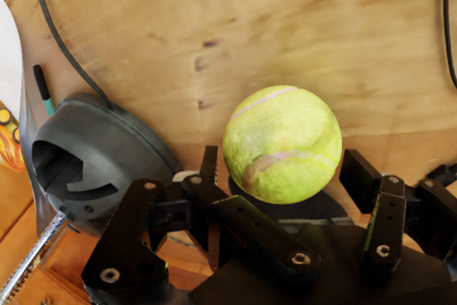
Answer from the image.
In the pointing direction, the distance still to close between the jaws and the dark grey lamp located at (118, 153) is 3.7 cm.
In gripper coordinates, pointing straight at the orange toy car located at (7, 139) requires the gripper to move down.
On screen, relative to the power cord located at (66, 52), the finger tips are lower.
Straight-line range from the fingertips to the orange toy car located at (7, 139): 40.9 cm.
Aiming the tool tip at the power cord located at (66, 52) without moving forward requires 15.7 cm to the left and 6.1 cm up.
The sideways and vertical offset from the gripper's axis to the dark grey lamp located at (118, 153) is 11.6 cm to the left and 1.8 cm down.
